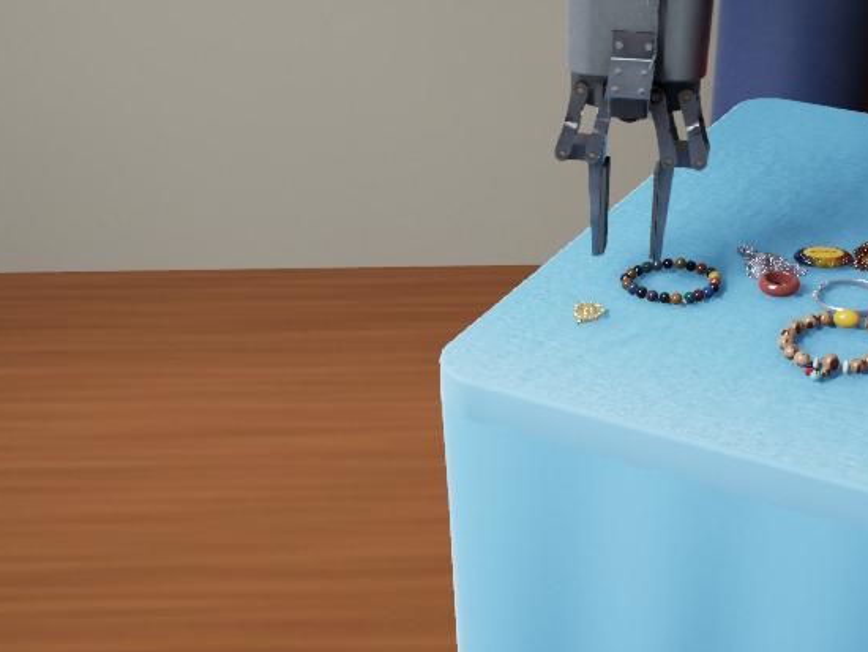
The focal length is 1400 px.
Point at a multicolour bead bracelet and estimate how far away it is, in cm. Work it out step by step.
Pixel: (635, 291)
Opposite edges: (620, 281), (720, 281)
Size in the image = 720 - 620 = 100 px
Real size ≈ 6.9 cm
Depth = focal length * real size / size in the image = 1400 * 6.9 / 100 = 96.6 cm
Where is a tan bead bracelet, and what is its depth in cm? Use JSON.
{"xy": [802, 357], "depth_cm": 86.5}
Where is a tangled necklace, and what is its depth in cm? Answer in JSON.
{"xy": [763, 266], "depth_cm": 98.6}
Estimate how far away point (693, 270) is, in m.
0.983
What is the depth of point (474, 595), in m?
0.949
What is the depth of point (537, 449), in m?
0.855
